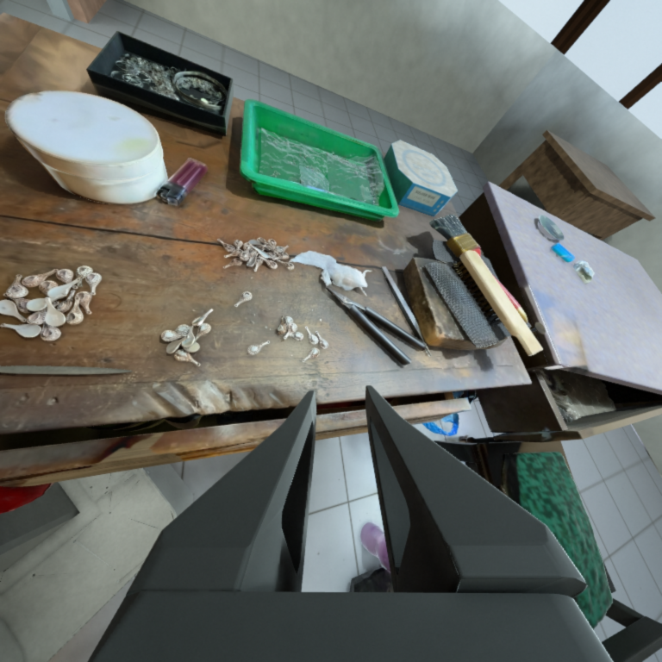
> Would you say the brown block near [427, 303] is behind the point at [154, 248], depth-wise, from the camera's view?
Yes.
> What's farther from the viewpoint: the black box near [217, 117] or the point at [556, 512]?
The point at [556, 512].
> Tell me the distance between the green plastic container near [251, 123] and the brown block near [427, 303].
0.353 m.
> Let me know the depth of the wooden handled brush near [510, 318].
0.278 m.
